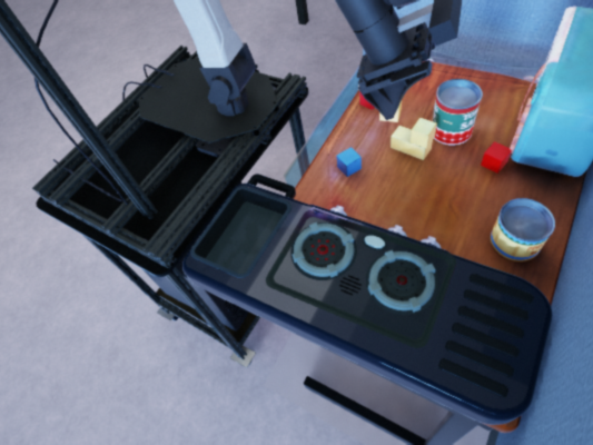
**Question:** Find the depth of the red block located at (498, 155). Give it in mm.
**Answer:** Around 654 mm

**Question:** Point (42, 207) is how far from the camera (mm)?
**Answer:** Around 819 mm

**Question:** How far does the yellow block located at (401, 138) lie from the point of view of this shot (mm)?
**Answer:** Around 702 mm

**Question:** How far is the red block located at (498, 155) away from point (361, 355) (mm)?
**Answer:** Around 376 mm

**Question:** How far is the yellow block located at (401, 138) away from the blue block located at (352, 157) (mm)?
**Answer:** Around 87 mm

